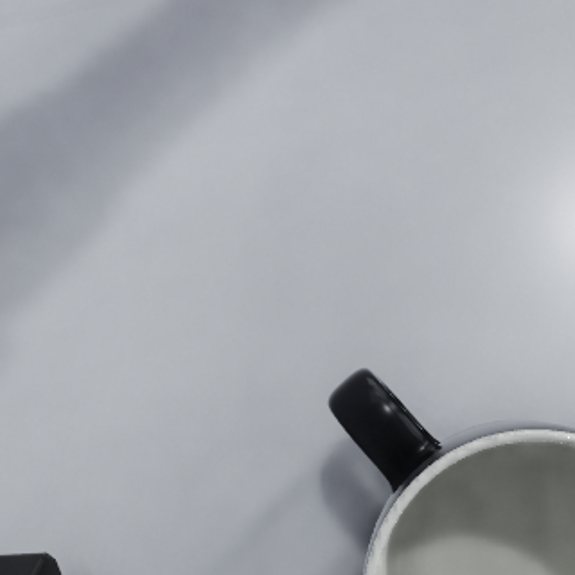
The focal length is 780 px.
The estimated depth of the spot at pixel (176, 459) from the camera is 29cm.
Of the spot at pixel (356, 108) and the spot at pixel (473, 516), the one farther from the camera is the spot at pixel (356, 108).
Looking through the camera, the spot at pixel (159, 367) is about 30cm away.
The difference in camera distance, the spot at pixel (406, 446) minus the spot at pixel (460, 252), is -8cm.
